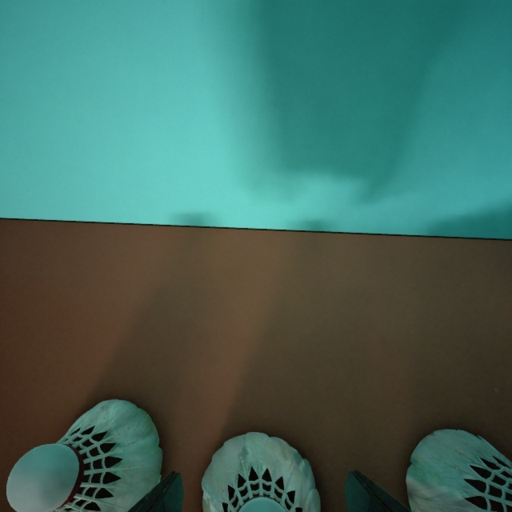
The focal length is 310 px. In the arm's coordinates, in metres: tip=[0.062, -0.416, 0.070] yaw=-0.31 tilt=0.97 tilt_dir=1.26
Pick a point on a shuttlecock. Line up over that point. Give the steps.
Shuttlecock: pixel (222, 470)
Where the gripper would land: (261, 461)
Gap right in the picture ≈ -0.020 m
Gap up in the picture ≈ -0.004 m
Picture right, in the arm's axes = (cos(yaw), sin(yaw)) = (cos(-0.31), sin(-0.31)) = (0.952, -0.305)
Picture up, in the arm's axes = (-sin(yaw), cos(yaw)) = (0.305, 0.952)
Move = gap right × picture right + gap up × picture up = -0.020 × (0.952, -0.305) + (-0.004) × (0.305, 0.952) = (-0.020, 0.002) m
New position = tip + move = (0.062, -0.416) + (-0.020, 0.002) = (0.042, -0.414) m
Distance to move = √((-0.020)² + 0.002²) = 0.02010 m
Lined up before the move (within 0.02 m)? 0.02010 ≥ 0.02, so no
